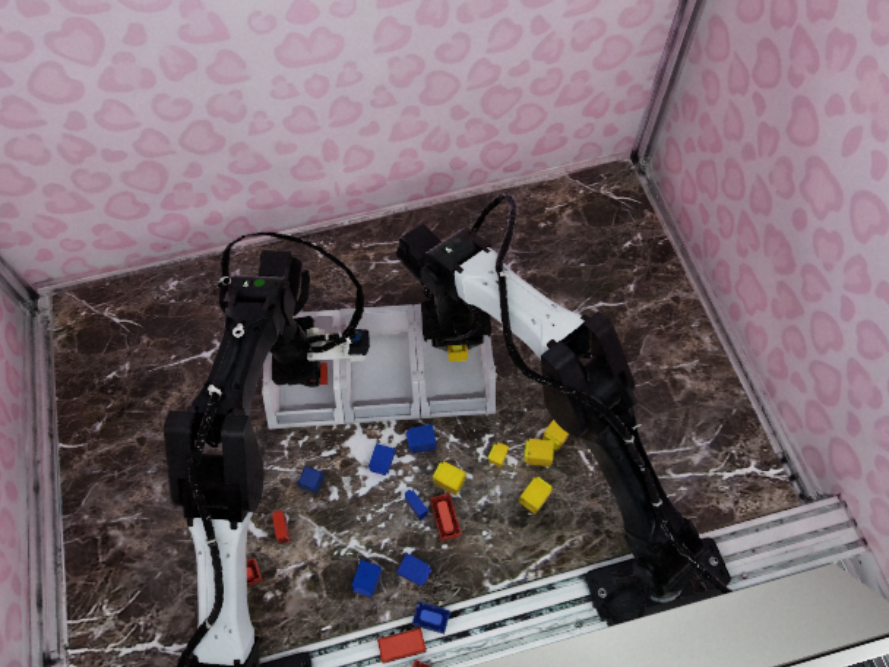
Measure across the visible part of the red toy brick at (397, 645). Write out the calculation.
Real size ≈ 6.2 cm
Edge pixels: (380, 651), (423, 639)
Size in pixels = √((423 - 380)² + (651 - 639)²) = 45 px
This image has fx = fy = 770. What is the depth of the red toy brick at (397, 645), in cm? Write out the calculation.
Distance = focal length × real size / size in pixels = 770 × 6.2 / 45 = 106.1 cm
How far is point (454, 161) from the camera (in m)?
1.415
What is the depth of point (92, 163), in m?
1.199
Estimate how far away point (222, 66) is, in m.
1.114
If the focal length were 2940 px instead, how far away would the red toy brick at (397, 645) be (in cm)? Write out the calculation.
Distance = focal length × real size / size in pixels = 2940 × 6.2 / 45 = 405.1 cm
